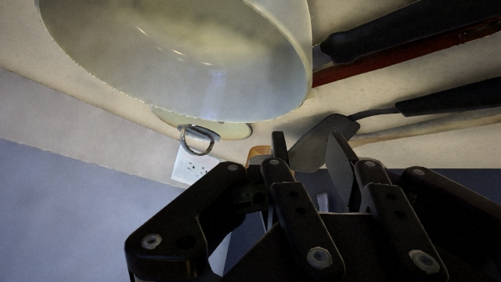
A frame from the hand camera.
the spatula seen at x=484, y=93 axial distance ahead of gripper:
7.9 centimetres
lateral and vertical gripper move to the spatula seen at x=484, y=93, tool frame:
16.2 centimetres right / 1.3 centimetres up
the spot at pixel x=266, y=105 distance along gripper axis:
9.1 centimetres
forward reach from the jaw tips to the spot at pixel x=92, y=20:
7.6 centimetres
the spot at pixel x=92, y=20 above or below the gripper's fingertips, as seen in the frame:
above
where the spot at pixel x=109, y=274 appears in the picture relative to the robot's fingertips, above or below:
below
